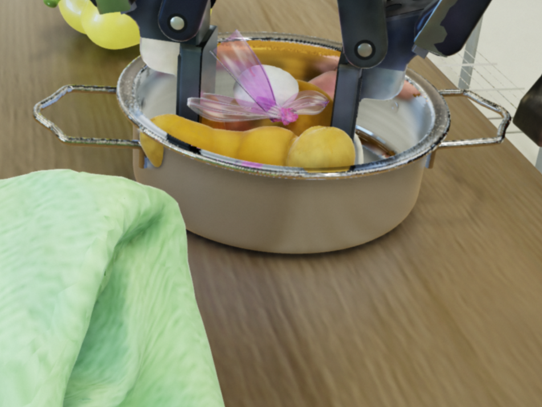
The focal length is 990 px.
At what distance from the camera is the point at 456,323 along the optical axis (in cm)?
25.9

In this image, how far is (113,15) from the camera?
376mm

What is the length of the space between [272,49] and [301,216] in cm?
9.0

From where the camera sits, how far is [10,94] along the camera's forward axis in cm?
35.2

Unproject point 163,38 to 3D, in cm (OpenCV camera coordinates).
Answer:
(-3.1, -4.7, 28.5)

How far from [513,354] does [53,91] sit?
19.2 cm

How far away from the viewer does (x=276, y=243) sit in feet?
0.894

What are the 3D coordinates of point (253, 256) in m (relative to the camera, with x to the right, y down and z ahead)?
(-0.005, 0.015, 0.278)

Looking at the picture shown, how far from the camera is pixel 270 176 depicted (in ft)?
0.840

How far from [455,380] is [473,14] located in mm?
96

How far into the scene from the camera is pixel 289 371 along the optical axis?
237 millimetres

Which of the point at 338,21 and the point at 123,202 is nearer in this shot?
the point at 123,202

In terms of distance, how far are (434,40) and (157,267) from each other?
0.362 feet

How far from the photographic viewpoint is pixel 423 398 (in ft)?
0.764

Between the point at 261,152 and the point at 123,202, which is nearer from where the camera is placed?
the point at 123,202

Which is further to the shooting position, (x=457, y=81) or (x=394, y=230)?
(x=457, y=81)

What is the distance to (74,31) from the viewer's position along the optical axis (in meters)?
0.407
